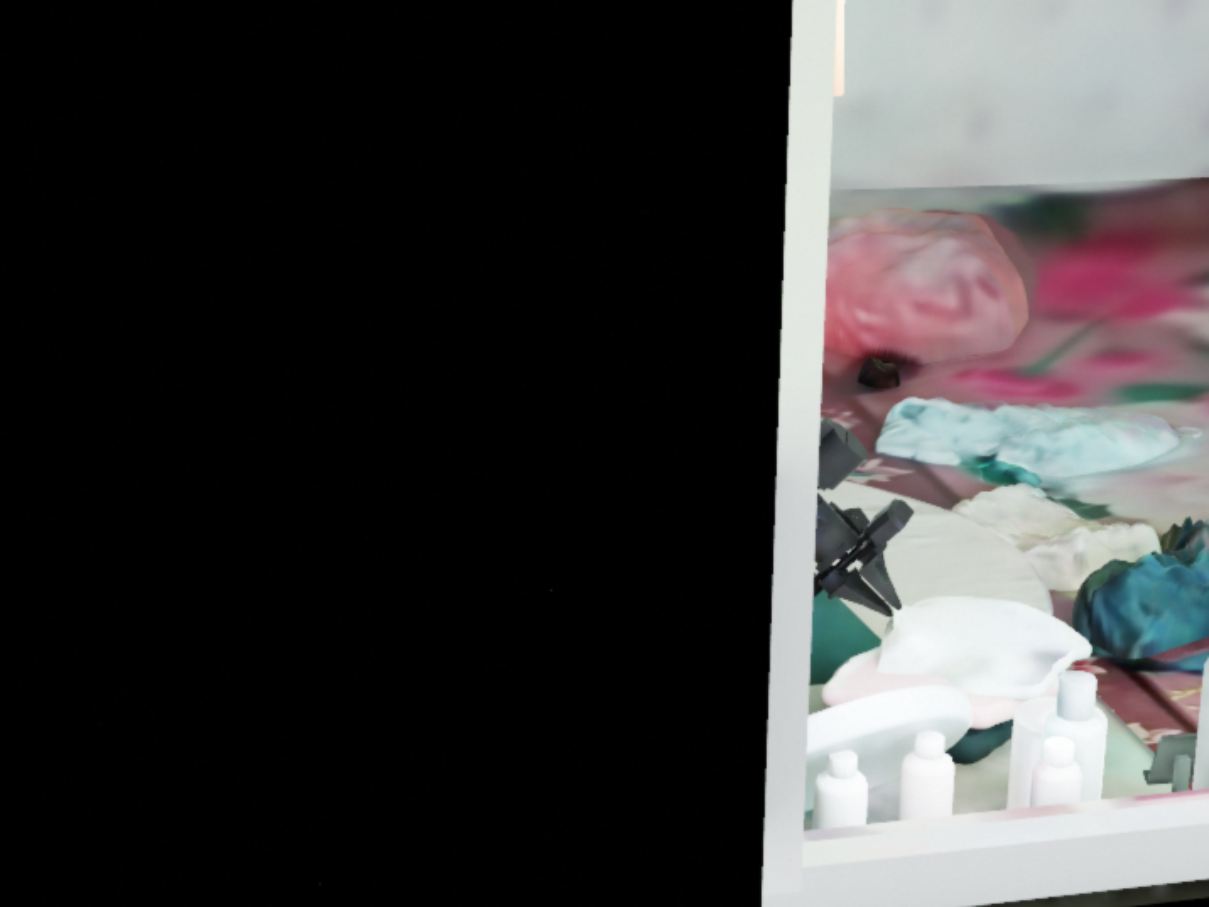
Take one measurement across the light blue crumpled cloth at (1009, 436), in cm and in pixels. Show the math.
Physical size ~ 46.7 cm
Endpoints: (881, 429), (1173, 447)
Apparent size = sqrt((1173 - 881)**2 + (447 - 429)**2) = 293 px
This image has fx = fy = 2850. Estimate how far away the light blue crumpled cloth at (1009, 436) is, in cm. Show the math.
Depth = focal length * physical size / apparent size = 2850 * 46.7 / 293 = 454.2 cm
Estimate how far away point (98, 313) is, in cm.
218.0
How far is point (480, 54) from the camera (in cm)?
219.2
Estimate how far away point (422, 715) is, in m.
2.40
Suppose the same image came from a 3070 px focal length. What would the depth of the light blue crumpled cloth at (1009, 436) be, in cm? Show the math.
Depth = focal length * physical size / apparent size = 3070 * 46.7 / 293 = 489.3 cm
